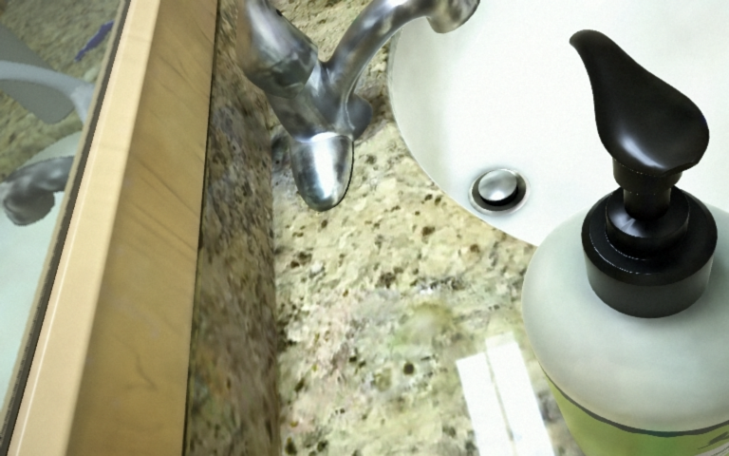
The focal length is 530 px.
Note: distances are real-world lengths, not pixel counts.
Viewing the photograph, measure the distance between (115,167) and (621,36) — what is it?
477 mm

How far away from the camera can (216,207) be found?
314mm

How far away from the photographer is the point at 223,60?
40.4 centimetres

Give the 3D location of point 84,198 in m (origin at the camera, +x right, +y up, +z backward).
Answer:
(-0.120, 0.013, -0.226)

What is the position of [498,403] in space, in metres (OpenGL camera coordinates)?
(0.065, -0.084, -0.253)

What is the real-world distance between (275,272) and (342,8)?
0.934 feet

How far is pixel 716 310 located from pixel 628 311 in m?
0.02

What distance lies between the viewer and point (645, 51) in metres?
0.49

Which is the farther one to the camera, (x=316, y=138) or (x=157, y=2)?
(x=316, y=138)

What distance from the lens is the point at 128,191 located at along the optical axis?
241mm

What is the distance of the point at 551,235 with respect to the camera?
156 mm

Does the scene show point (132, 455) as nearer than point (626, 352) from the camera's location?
No

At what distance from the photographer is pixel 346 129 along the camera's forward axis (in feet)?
1.27

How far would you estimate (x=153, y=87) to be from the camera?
0.29 metres

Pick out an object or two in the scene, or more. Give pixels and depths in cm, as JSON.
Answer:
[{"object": "sink drain stopper", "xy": [488, 188], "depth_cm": 50.1}, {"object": "faucet", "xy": [282, 49], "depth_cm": 33.7}]

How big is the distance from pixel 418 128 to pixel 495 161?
85mm

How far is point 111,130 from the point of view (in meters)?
0.26

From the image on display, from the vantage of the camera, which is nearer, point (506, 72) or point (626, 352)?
point (626, 352)
